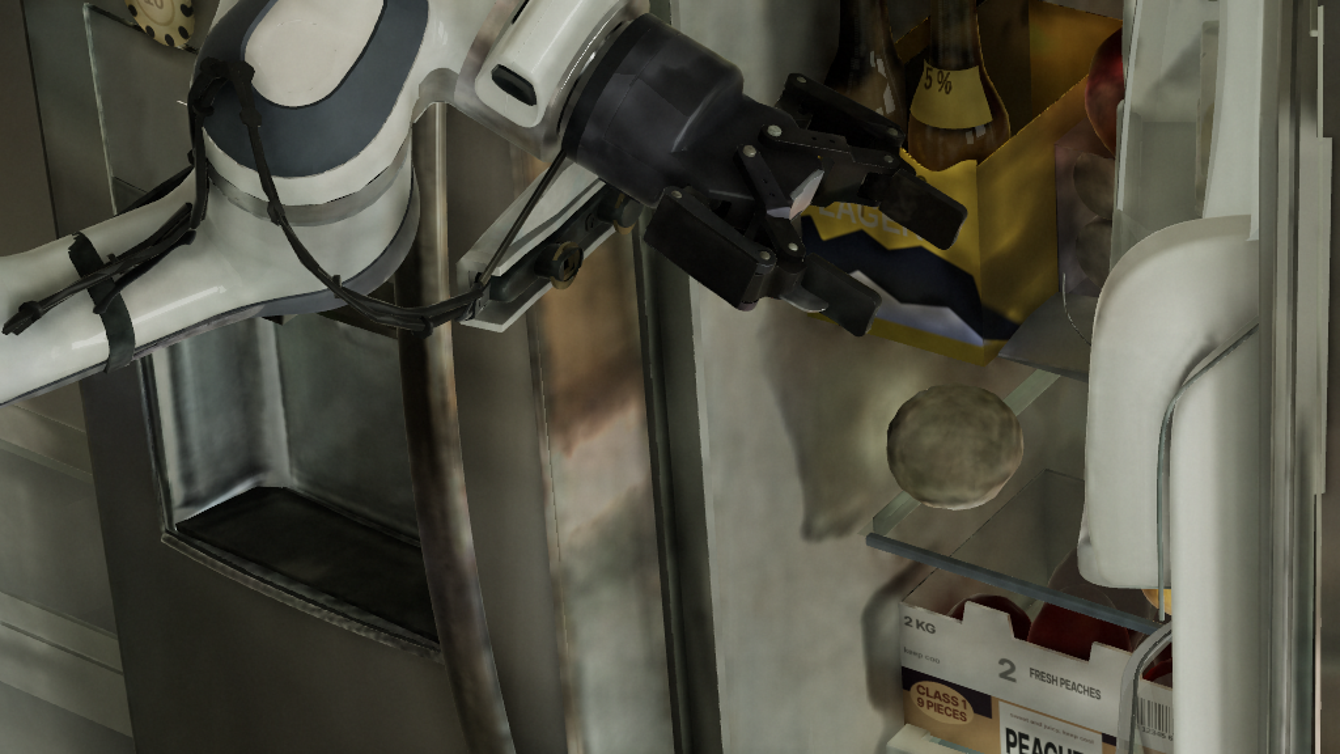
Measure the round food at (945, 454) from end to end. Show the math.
True size: about 8.1 cm
Opposite edges: (912, 496), (994, 393)
Size in pixels = sqrt((994 - 912)^2 + (496 - 393)^2) = 132 px
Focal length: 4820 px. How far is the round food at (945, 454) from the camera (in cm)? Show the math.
Depth = focal length * true size / size in pixels = 4820 * 8.1 / 132 = 295.8 cm
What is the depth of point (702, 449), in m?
2.832
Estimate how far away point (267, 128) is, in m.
2.074
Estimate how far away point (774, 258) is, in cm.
205.7
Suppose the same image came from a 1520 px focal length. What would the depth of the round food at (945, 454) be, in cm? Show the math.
Depth = focal length * true size / size in pixels = 1520 * 8.1 / 132 = 93.3 cm
